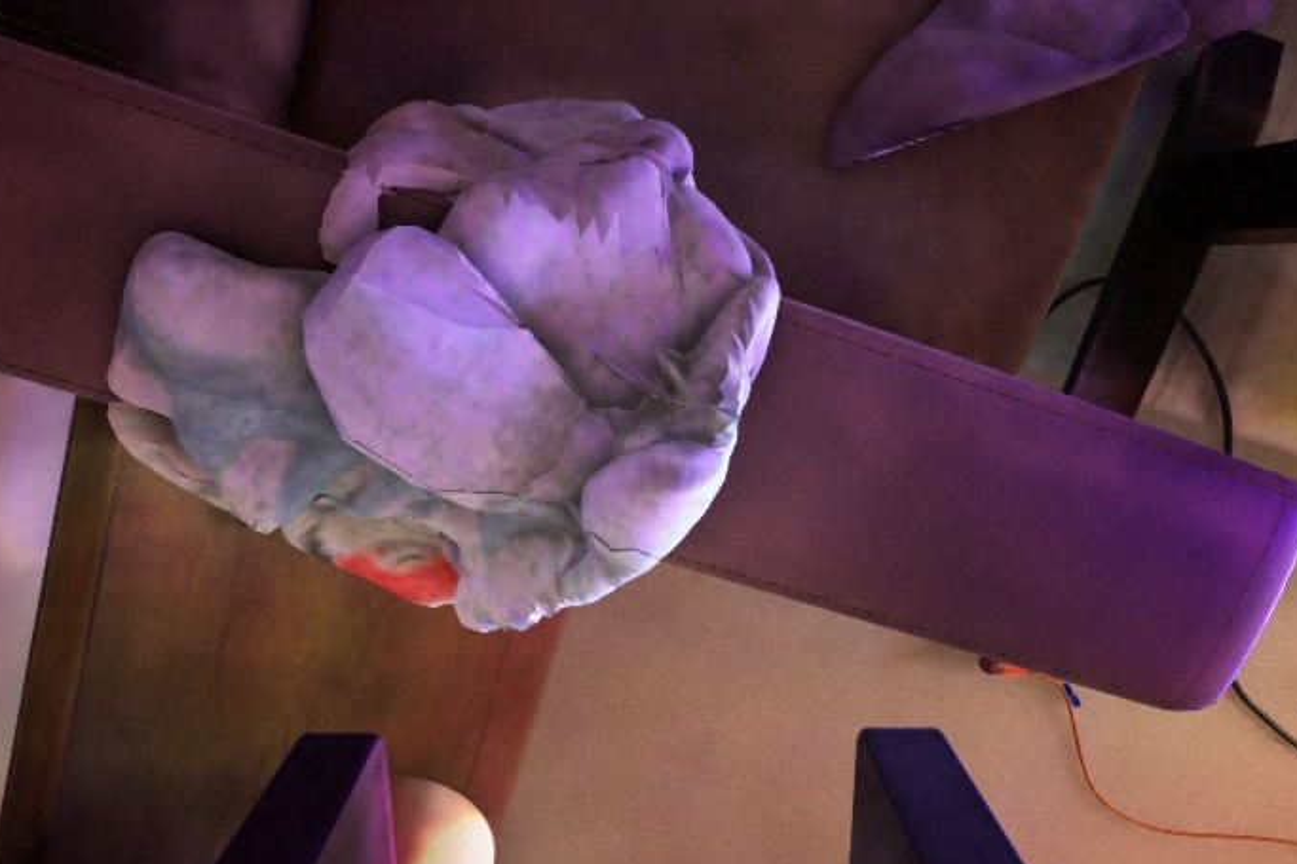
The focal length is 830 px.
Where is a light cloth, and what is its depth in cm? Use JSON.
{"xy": [325, 405], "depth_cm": 26.4}
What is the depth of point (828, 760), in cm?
112.4
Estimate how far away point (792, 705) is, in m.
1.100
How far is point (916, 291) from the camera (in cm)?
52.1
